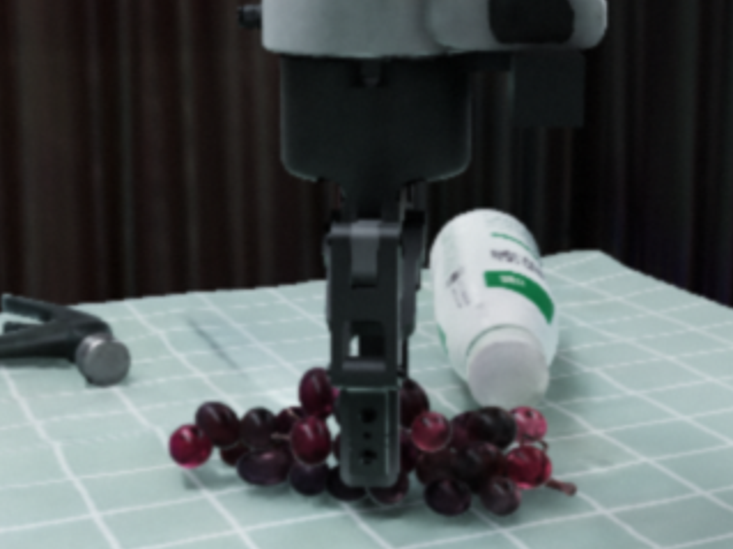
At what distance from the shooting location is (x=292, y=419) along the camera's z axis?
0.613 metres

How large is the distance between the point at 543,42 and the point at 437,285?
257mm

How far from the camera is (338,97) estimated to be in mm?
537

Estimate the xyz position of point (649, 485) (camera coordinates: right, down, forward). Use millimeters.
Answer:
(118, 88, 619)

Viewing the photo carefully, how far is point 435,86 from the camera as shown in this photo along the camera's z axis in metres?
0.541

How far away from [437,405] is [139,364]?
0.170m

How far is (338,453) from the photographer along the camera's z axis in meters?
0.583

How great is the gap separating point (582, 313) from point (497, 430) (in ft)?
0.958

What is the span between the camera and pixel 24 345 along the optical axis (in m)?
0.755

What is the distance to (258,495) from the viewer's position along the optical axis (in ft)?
1.976

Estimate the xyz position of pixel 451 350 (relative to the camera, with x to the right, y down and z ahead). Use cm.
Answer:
(4.1, 3.6, 70.6)

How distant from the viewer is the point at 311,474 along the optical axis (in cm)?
59.4

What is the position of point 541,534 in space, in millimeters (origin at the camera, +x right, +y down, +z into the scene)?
(67, 100, 570)

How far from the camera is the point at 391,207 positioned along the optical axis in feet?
1.785

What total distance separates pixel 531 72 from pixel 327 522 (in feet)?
0.635

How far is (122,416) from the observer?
69.4 centimetres
